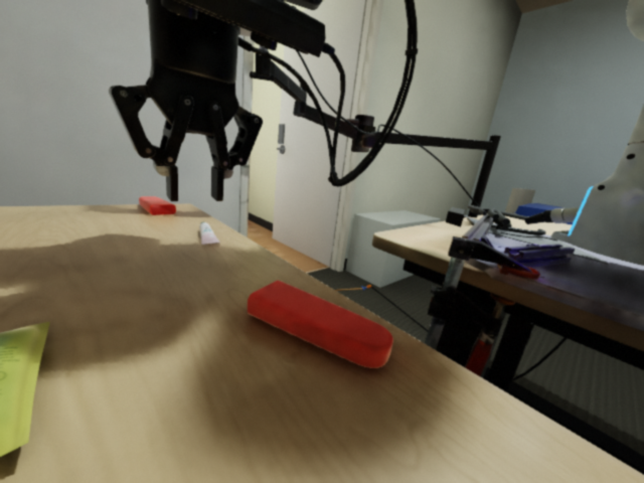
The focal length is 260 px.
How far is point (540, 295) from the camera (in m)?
0.330
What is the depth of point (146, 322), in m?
0.194
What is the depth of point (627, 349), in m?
0.328
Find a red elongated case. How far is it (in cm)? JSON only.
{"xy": [371, 342], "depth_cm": 17.5}
